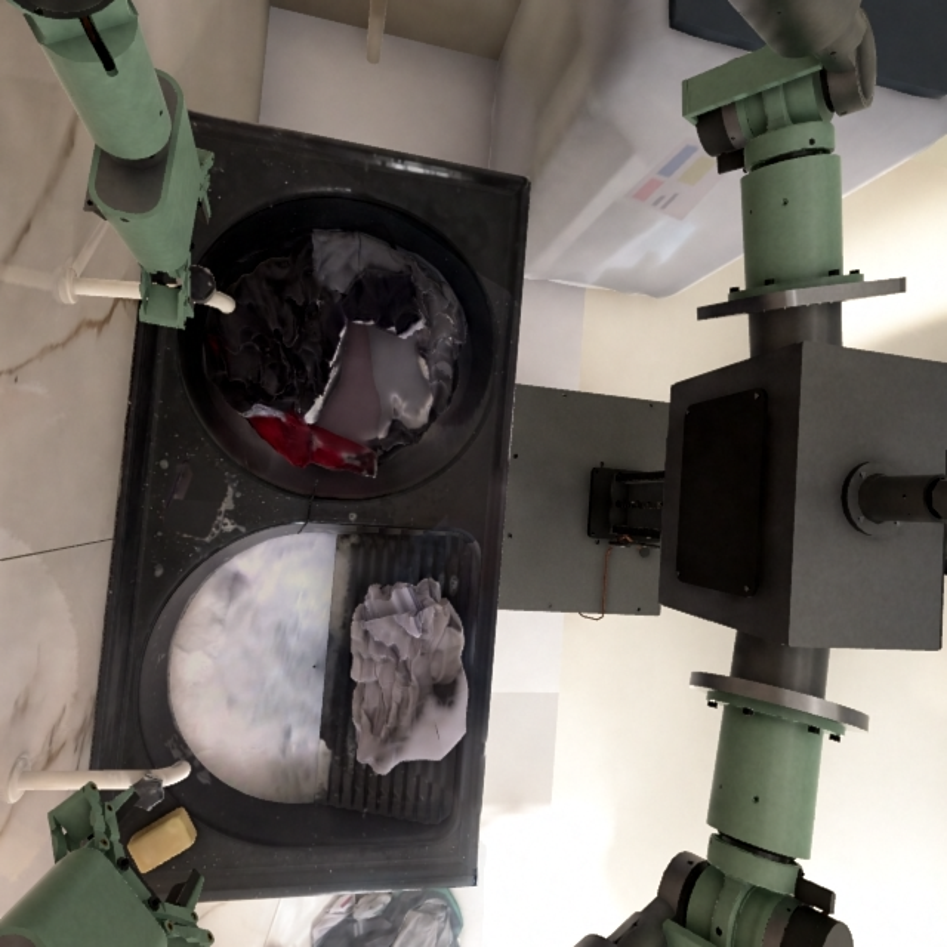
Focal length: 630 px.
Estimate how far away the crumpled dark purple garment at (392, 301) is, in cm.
102.7
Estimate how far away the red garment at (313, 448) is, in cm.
96.3
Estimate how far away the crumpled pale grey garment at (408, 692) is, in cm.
91.5
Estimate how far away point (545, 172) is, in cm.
127.9
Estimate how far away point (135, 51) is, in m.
0.301
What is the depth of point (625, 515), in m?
1.462
